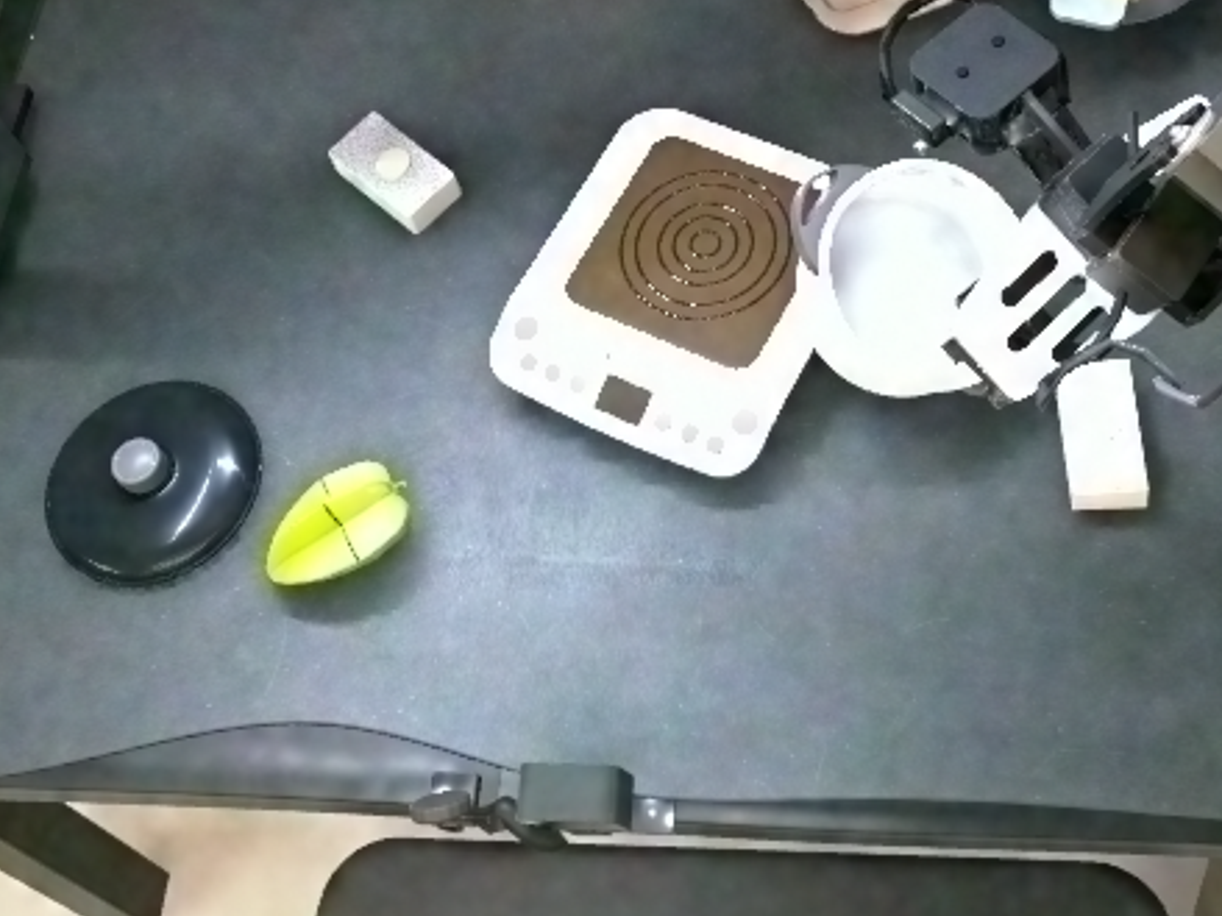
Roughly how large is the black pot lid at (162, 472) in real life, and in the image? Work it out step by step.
Actual size ≈ 11.5 cm
Opposite edges: (71, 564), (235, 401)
Size in pixels = √((235 − 71)² + (564 − 401)²) = 231 px
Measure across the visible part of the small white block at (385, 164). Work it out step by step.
Actual size ≈ 7.3 cm
Opposite edges: (346, 133), (444, 211)
Size in pixels = √((444 − 346)² + (211 − 133)²) = 125 px
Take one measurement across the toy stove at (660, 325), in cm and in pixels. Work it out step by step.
Actual size ≈ 17.9 cm
Opposite edges: (606, 434), (754, 139)
Size in pixels = √((754 − 606)² + (434 − 139)²) = 330 px
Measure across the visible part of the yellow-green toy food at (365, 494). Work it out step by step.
Actual size ≈ 4.4 cm
Opposite edges: (350, 468), (395, 542)
Size in pixels = √((395 − 350)² + (542 − 468)²) = 87 px
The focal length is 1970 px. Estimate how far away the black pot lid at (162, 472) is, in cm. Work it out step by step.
Distance from the camera = focal length × actual size / size in pixels = 1970 × 11.5 / 231 = 98.1 cm
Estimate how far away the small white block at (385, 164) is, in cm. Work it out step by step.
Distance from the camera = focal length × actual size / size in pixels = 1970 × 7.3 / 125 = 115.0 cm
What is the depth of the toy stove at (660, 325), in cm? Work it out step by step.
Distance from the camera = focal length × actual size / size in pixels = 1970 × 17.9 / 330 = 106.9 cm
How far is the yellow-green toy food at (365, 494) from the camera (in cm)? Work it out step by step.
Distance from the camera = focal length × actual size / size in pixels = 1970 × 4.4 / 87 = 99.6 cm
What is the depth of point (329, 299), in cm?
107.8
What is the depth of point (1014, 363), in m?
0.777
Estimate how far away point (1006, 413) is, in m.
0.988
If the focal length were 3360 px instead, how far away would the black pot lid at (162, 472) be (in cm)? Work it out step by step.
Distance from the camera = focal length × actual size / size in pixels = 3360 × 11.5 / 231 = 167.3 cm
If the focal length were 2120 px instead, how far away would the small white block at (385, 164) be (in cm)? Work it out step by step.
Distance from the camera = focal length × actual size / size in pixels = 2120 × 7.3 / 125 = 123.8 cm
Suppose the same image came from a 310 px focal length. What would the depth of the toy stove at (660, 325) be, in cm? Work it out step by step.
Distance from the camera = focal length × actual size / size in pixels = 310 × 17.9 / 330 = 16.8 cm
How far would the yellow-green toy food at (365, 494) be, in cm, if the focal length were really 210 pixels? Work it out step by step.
Distance from the camera = focal length × actual size / size in pixels = 210 × 4.4 / 87 = 10.6 cm
